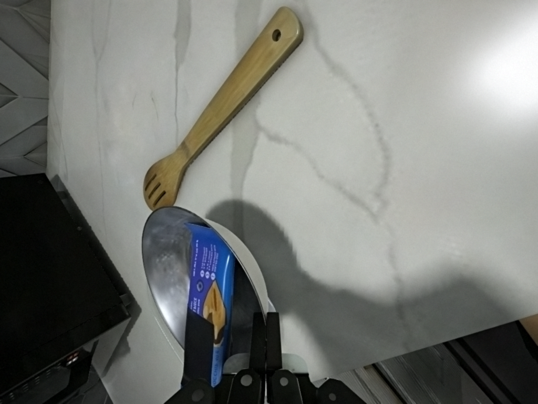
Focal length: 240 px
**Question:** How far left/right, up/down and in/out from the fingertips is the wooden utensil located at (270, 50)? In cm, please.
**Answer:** Right by 0.2 cm, then up by 17.2 cm, then forward by 8.5 cm

